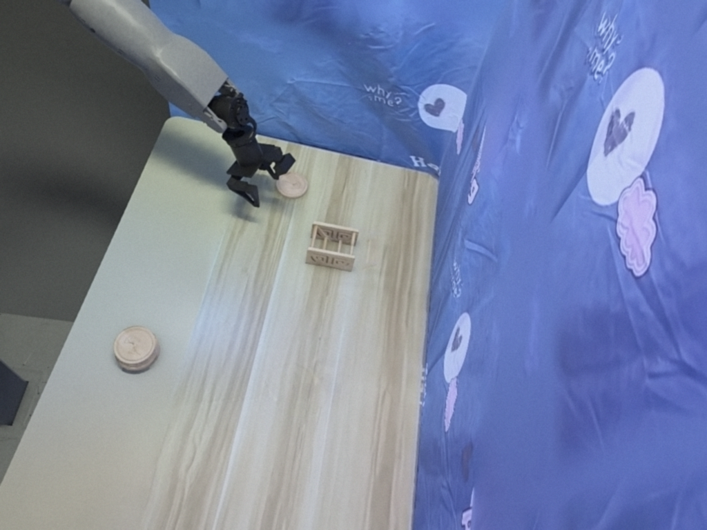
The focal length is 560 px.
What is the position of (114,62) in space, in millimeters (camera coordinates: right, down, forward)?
(-1074, -910, 2519)

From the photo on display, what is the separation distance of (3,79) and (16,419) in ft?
5.267

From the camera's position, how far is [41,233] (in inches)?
80.70

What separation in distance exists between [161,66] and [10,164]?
1518 mm

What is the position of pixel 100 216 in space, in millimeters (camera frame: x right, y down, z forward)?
(-956, -184, 2120)

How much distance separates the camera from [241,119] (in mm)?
1109

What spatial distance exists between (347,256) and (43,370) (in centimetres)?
96.3

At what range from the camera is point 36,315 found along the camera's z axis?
189.7 cm

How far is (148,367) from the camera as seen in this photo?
112.0 centimetres

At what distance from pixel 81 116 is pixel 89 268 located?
0.742 meters

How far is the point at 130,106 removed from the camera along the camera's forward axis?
2406 millimetres

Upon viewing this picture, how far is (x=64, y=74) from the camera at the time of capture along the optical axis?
2.441 meters

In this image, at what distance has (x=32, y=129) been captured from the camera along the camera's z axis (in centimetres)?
227.4

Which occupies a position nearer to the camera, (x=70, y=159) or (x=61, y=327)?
(x=61, y=327)

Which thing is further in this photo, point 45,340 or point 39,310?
point 39,310

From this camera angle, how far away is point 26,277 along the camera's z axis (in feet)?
6.423

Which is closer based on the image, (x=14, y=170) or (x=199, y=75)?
(x=199, y=75)
